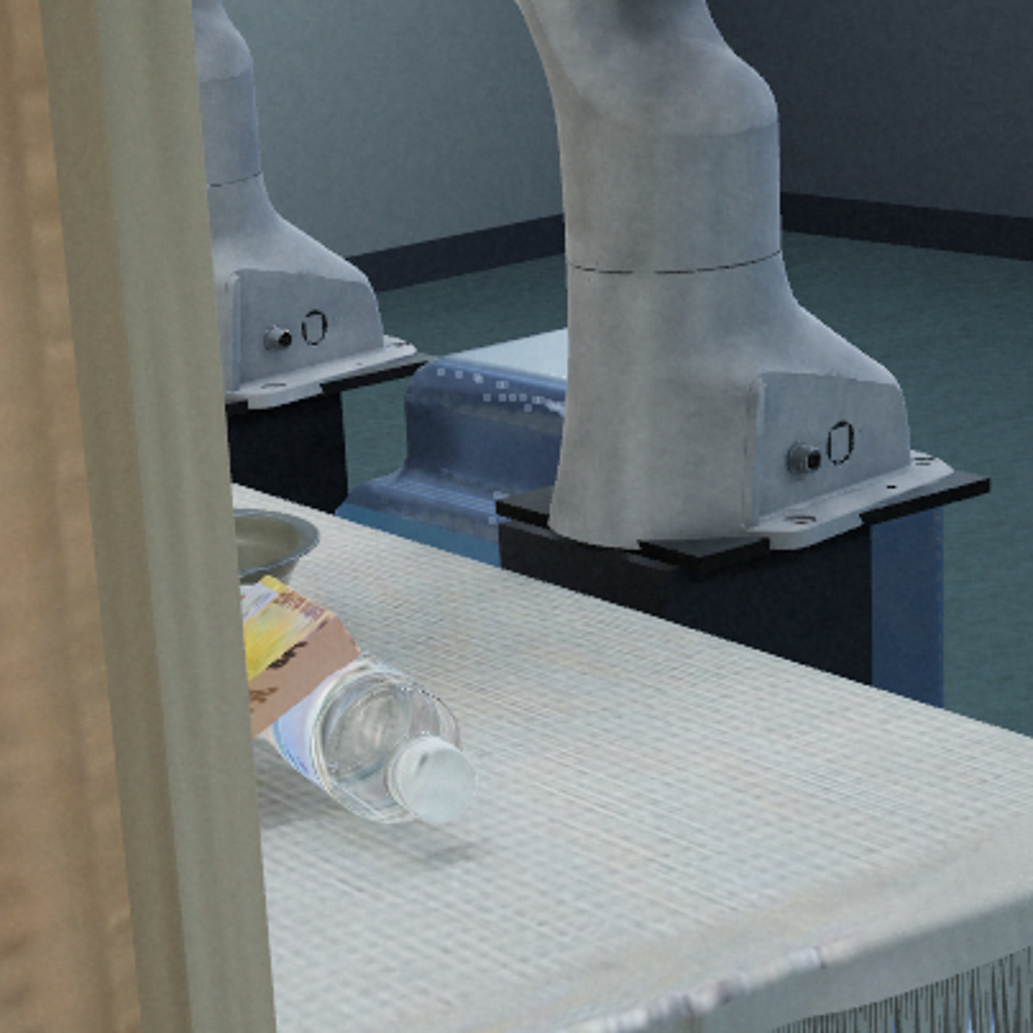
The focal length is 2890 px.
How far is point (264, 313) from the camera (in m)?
1.89
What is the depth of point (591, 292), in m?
1.47
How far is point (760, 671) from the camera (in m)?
1.28
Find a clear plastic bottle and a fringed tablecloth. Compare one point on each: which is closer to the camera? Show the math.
Clear plastic bottle: pixel (387, 706), depth ≈ 111.5 cm
Fringed tablecloth: pixel (614, 970), depth ≈ 99.3 cm
Compare the depths: 99.3 < 111.5
Closer: fringed tablecloth
